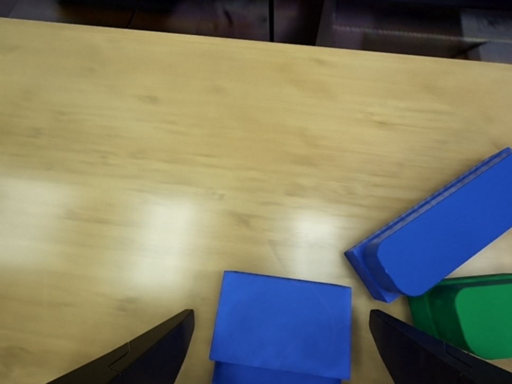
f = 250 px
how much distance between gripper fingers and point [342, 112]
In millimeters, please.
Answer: 146 millimeters
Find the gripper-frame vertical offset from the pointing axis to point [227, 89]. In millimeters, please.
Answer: up by 121 millimeters
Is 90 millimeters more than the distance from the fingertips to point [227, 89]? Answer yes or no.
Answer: no
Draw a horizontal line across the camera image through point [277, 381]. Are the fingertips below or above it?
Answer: above
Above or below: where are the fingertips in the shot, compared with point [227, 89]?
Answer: below
